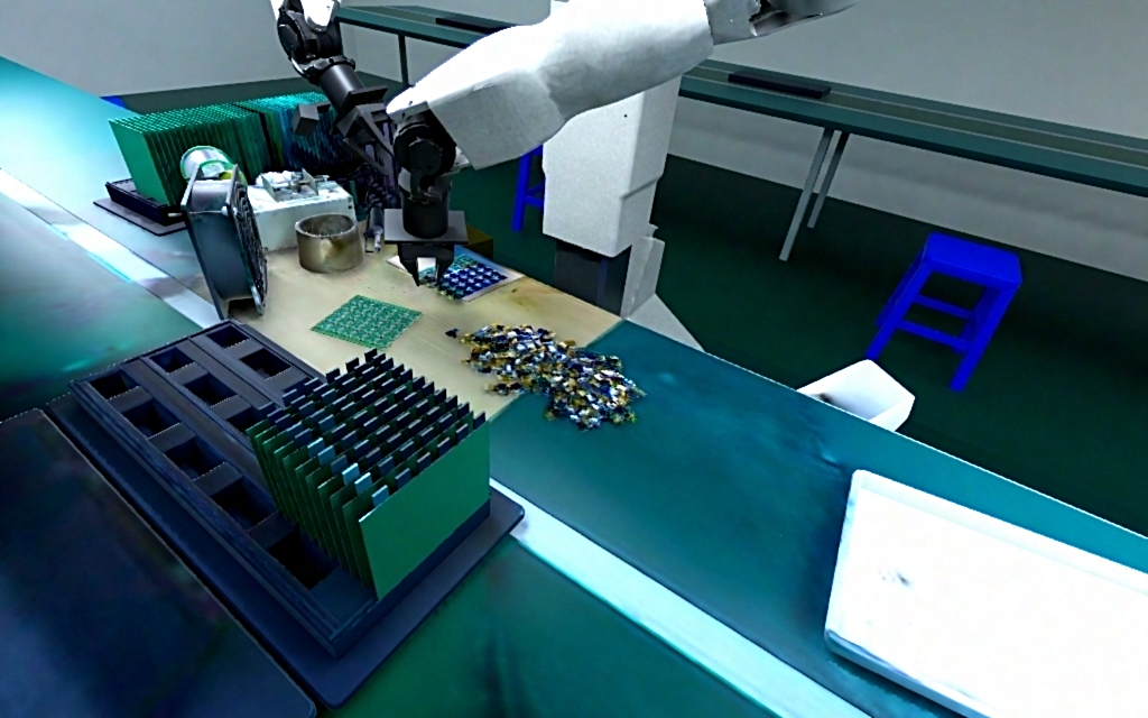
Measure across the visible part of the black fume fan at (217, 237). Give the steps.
Physical size ≈ 18.7 cm
Edges: (197, 166), (235, 299)
Size in the image = √((235 - 197)² + (299 - 166)²) = 138 px
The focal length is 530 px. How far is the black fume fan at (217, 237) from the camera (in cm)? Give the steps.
Distance from the camera = focal length · physical size / size in the image = 530 · 18.7 / 138 = 71.8 cm
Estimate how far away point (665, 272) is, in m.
2.598
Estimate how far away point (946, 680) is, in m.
0.425
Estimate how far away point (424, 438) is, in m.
0.397
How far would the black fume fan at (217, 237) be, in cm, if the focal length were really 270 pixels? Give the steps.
Distance from the camera = focal length · physical size / size in the image = 270 · 18.7 / 138 = 36.6 cm
